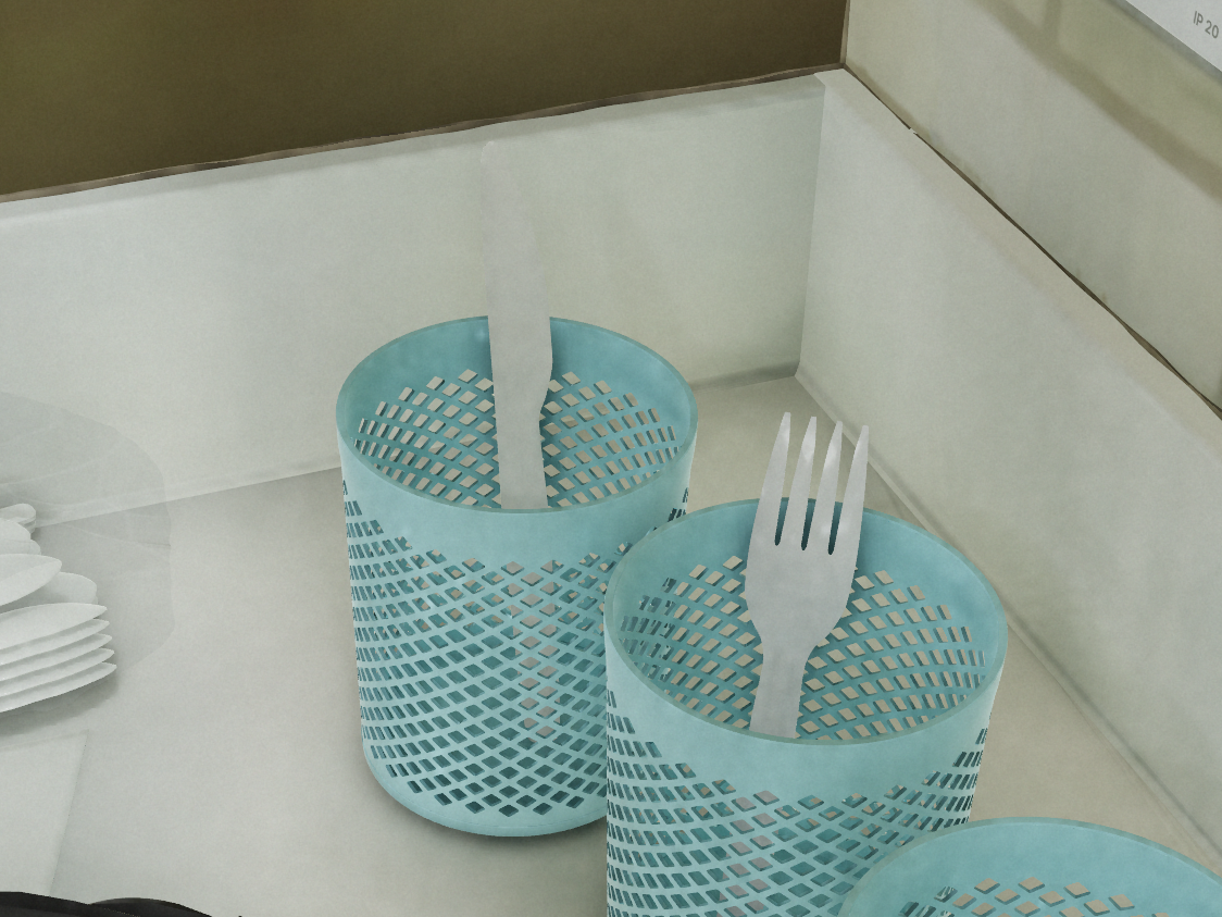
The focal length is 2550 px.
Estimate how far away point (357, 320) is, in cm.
79.3
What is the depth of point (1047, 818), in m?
0.526
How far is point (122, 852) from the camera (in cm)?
67.0
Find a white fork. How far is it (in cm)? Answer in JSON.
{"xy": [815, 591], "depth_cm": 61.3}
